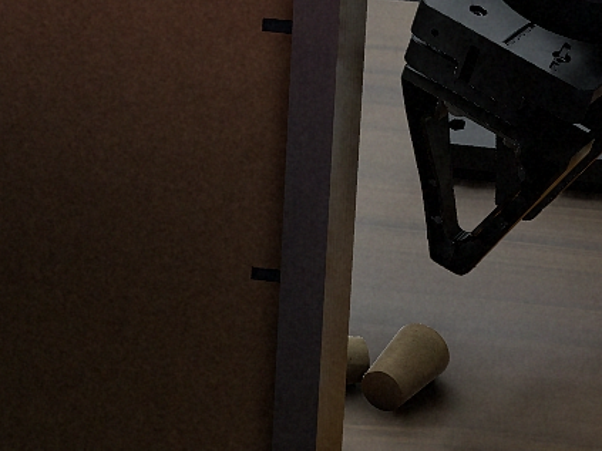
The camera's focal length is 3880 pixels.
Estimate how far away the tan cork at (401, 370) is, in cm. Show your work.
Actual span ≈ 3.5 cm
Endpoints: (370, 402), (438, 334)
Span in pixels = √((438 - 370)² + (402 - 334)²) = 96 px
Distance = focal length · actual span / span in pixels = 3880 · 3.5 / 96 = 141.5 cm
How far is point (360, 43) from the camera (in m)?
1.161
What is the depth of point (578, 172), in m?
1.297
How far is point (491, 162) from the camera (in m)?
1.485
